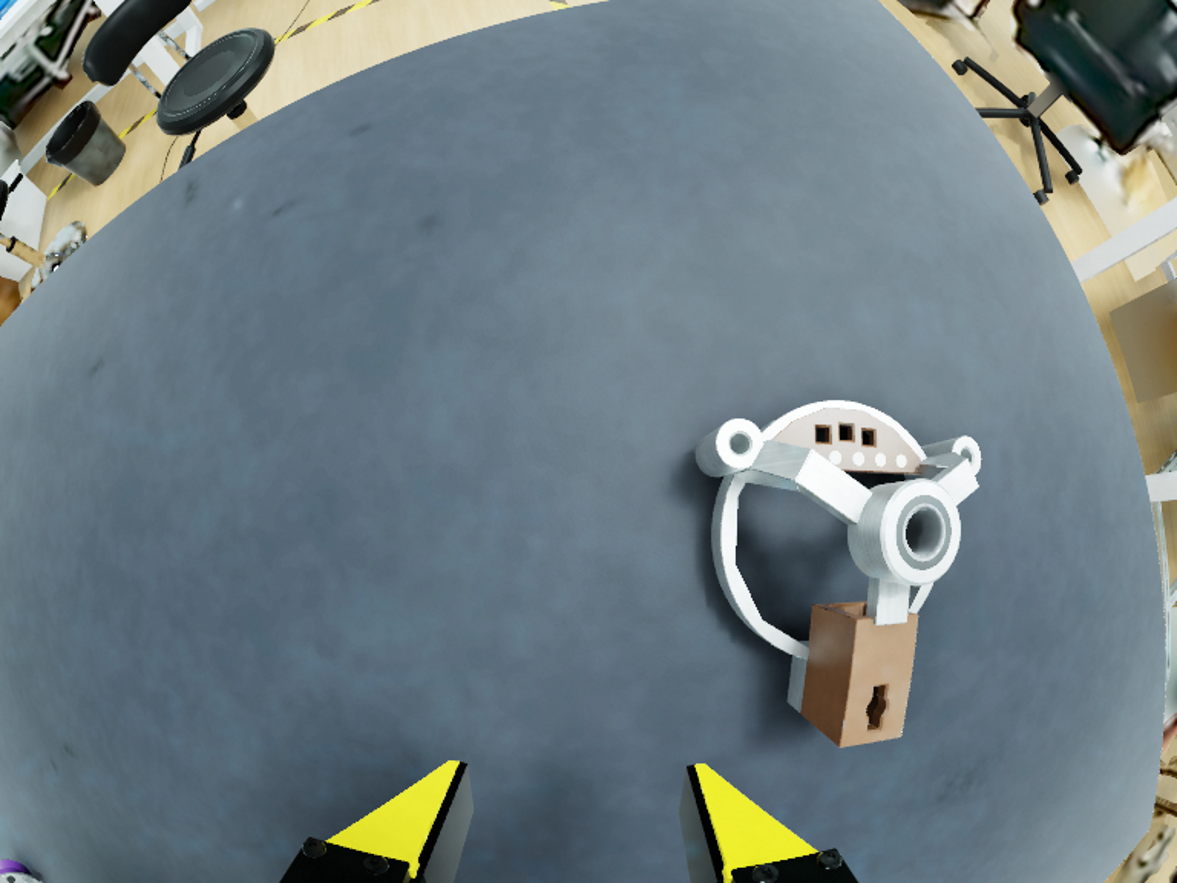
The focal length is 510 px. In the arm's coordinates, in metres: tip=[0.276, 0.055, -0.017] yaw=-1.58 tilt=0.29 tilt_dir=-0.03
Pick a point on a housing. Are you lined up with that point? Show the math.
Housing: pixel (863, 669)
Going straight down, the gripper lands at: (576, 682)
Error right in the image ≈ 0.086 m
Error up in the image ≈ 0.013 m
Image right, in the arm's axes = (cos(yaw), sin(yaw)) = (cos(-1.58), sin(-1.58)) = (-0.009, -1.000)
Image up, in the arm's axes = (-sin(yaw), cos(yaw)) = (1.000, -0.009)
Move = error right × image right + error up × image up = 0.086 × (-0.009, -1.000) + 0.013 × (1.000, -0.009) = (0.012, -0.086) m
New position = tip + move = (0.276, 0.055) + (0.012, -0.086) = (0.288, -0.031) m
Distance to move = √(0.012² + (-0.086)²) = 0.087 m
Lined up (within 0.02 m)? 0.087 ≥ 0.02, so no
